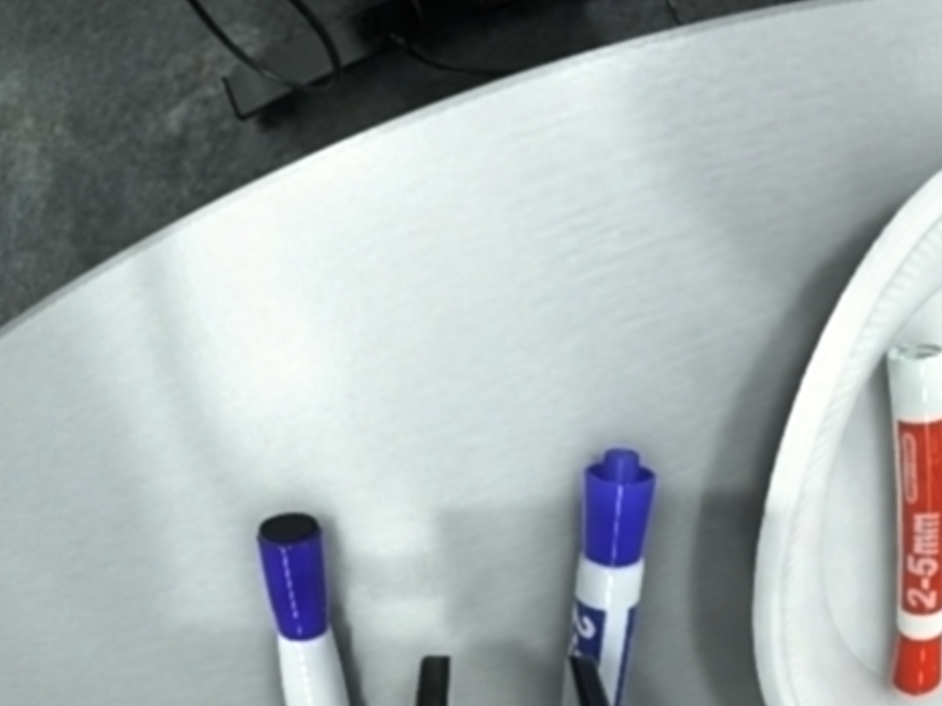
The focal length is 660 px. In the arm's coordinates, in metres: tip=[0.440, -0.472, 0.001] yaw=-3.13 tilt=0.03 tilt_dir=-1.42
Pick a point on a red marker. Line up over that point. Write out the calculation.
Red marker: pixel (928, 573)
Going straight down, the gripper lands at: (503, 614)
Error right in the picture ≈ 0.127 m
Error up in the picture ≈ 0.017 m
Picture right, in the arm's axes = (cos(yaw), sin(yaw)) = (cos(-3.13), sin(-3.13)) = (-1.000, -0.012)
Picture up, in the arm's axes = (-sin(yaw), cos(yaw)) = (0.012, -1.000)
Move = error right × picture right + error up × picture up = 0.127 × (-1.000, -0.012) + 0.017 × (0.012, -1.000) = (-0.127, -0.019) m
New position = tip + move = (0.440, -0.472) + (-0.127, -0.019) = (0.313, -0.491) m
Length of the move = √((-0.127)² + (-0.019)²) = 0.128 m
Lined up already (within 0.02 m)? 0.128 ≥ 0.02, so no
